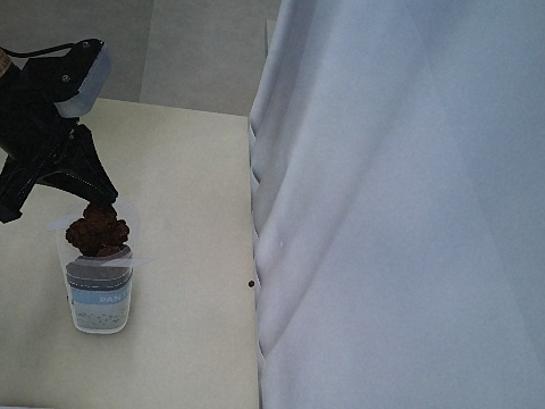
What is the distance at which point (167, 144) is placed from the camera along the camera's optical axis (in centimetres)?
83.3

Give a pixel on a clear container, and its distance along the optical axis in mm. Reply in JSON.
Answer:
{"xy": [93, 305], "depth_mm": 566}

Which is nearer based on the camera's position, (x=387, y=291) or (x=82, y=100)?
(x=387, y=291)

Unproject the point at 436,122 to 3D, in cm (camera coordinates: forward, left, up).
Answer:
(28.9, -8.6, 4.3)

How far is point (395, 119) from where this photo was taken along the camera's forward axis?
34.7 centimetres

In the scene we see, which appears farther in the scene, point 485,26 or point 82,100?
point 82,100

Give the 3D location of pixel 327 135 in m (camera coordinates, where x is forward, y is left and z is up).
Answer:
(0.496, -0.050, 0.062)

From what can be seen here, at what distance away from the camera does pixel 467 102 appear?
10.27 inches

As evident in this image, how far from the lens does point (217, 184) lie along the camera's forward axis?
80.4 centimetres

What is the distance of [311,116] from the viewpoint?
0.545m

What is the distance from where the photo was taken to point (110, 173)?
77.5cm

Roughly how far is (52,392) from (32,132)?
0.961 ft

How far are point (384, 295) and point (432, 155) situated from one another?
94 millimetres

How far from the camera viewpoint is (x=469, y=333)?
0.793 feet

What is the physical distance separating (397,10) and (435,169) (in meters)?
0.128

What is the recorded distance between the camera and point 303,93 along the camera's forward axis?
0.593 m

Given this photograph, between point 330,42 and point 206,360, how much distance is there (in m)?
0.376

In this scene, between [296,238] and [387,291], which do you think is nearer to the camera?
[387,291]
